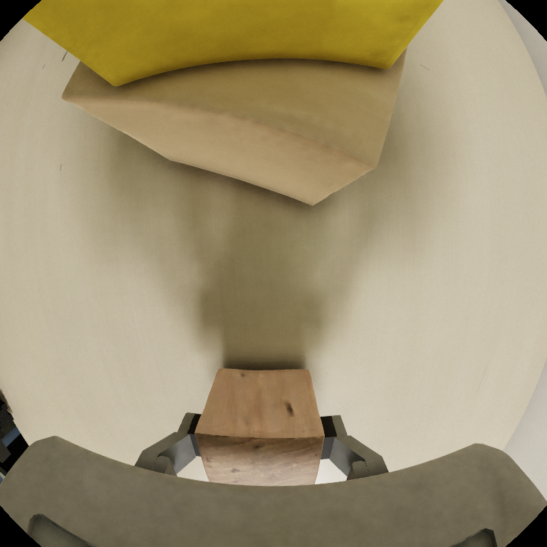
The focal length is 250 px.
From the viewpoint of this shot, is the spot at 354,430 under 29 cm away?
Yes
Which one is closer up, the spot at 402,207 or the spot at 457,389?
The spot at 402,207
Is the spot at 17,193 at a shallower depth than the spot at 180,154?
No
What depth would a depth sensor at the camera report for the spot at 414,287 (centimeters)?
Approx. 12.6 cm
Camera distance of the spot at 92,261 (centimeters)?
Approx. 12.5 cm
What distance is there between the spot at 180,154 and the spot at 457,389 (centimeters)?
Approx. 23.5 cm
